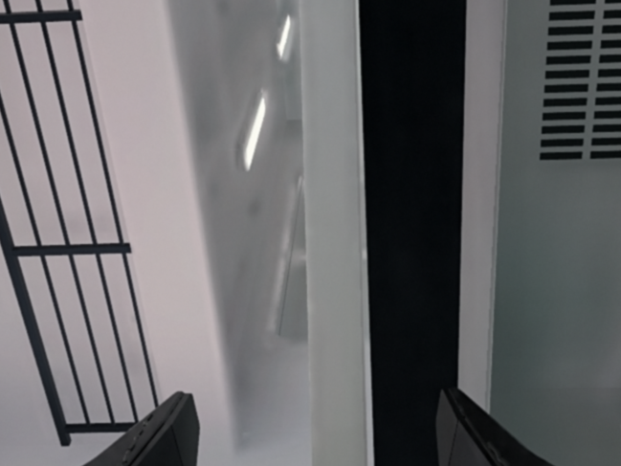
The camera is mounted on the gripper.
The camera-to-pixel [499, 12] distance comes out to 17.1 cm.
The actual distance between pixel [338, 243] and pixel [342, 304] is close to 1.0 cm.
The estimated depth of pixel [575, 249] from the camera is 43.1 cm.
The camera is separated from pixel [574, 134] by 40.4 cm.
